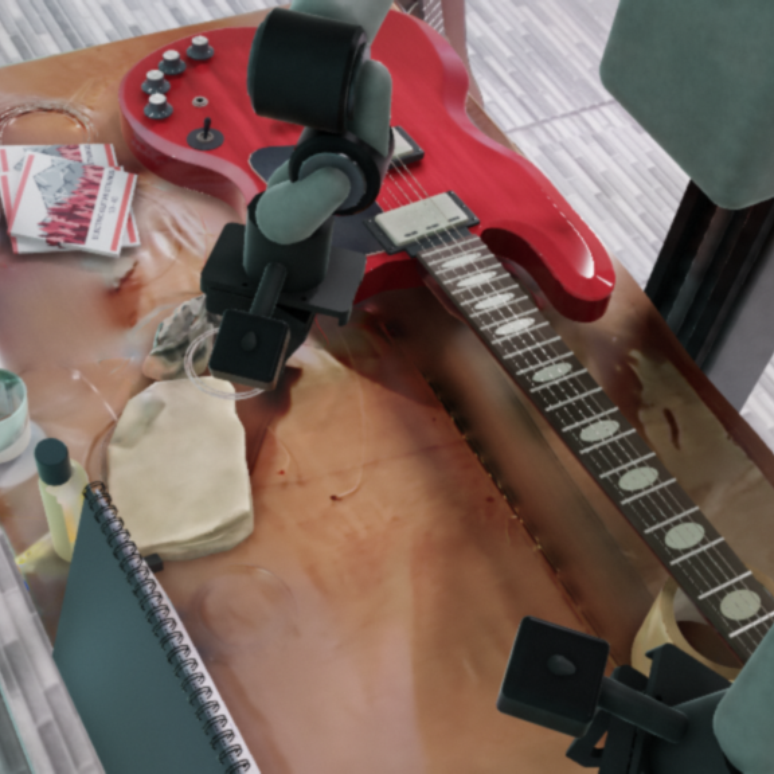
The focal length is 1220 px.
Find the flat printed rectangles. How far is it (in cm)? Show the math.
Position in the image: (42, 199)
Edges: (16, 192), (128, 217)
Span in the image = √((128 - 16)² + (217 - 192)²) = 115 px
Actual span ≈ 9.8 cm
Distance from the camera = focal length × actual span / span in the image = 1220 × 9.8 / 115 = 104.0 cm
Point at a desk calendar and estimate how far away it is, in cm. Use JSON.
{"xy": [135, 702], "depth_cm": 68.6}
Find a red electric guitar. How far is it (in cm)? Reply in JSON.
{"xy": [434, 110], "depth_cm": 111.6}
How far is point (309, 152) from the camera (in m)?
0.732
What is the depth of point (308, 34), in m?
0.693
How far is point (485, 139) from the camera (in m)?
1.102
